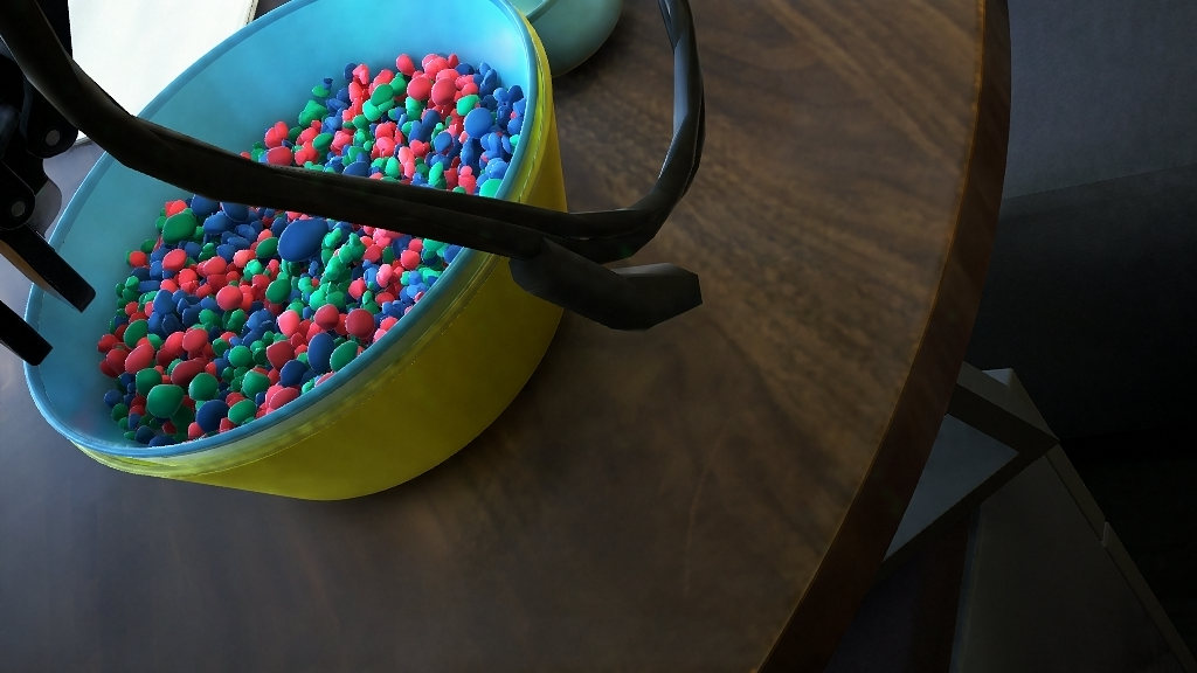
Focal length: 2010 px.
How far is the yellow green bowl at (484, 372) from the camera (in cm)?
55.7
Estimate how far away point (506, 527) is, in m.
0.550
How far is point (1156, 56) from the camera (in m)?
1.448
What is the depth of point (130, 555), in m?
0.625
